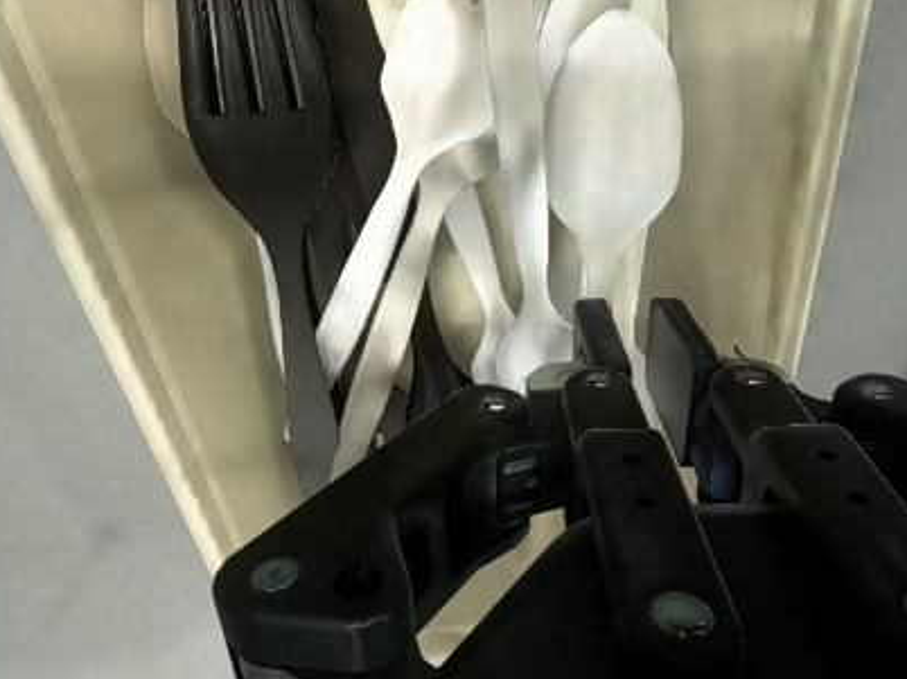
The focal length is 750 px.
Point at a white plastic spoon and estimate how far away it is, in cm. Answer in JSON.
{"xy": [603, 73], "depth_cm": 16.0}
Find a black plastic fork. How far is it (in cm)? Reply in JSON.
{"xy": [283, 188], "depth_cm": 16.1}
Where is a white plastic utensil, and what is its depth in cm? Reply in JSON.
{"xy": [465, 161], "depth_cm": 17.4}
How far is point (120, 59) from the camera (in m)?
0.15
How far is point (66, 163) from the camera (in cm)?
14.2
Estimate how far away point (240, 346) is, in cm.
19.8
